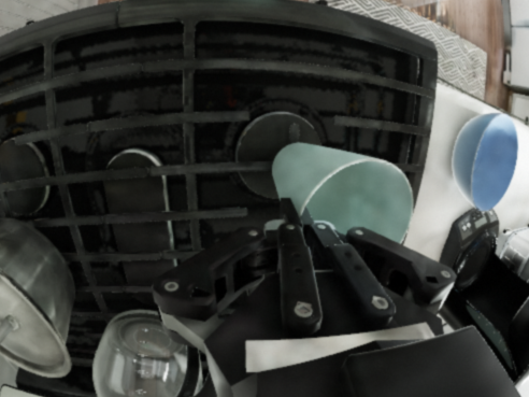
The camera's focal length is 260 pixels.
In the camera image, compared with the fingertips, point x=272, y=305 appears lower.
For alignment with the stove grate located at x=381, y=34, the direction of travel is right.
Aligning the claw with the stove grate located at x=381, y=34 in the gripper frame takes 4.7 in right and 6.1 in up.
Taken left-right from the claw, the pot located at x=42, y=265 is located 9.8 in left.
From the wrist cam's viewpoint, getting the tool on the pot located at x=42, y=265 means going down.
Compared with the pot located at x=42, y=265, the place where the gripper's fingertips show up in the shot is higher.
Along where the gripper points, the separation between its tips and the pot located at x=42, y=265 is 0.7 in.
